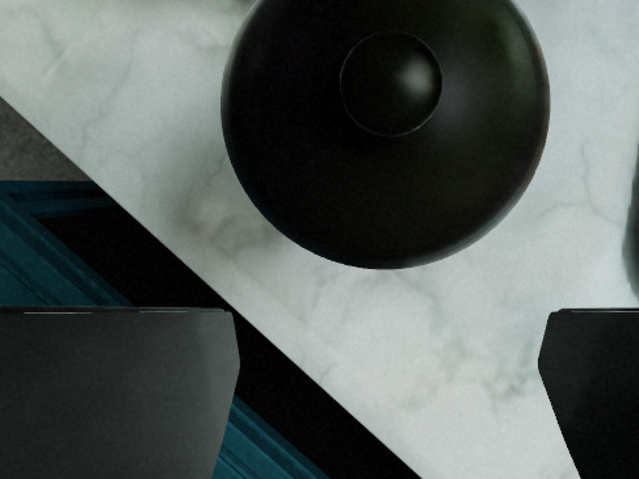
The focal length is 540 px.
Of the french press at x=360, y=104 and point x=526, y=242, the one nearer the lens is the french press at x=360, y=104.
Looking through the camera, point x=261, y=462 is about 44.5 cm away.
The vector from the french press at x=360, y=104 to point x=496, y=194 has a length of 5.2 cm.
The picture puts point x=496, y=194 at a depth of 14.8 cm.
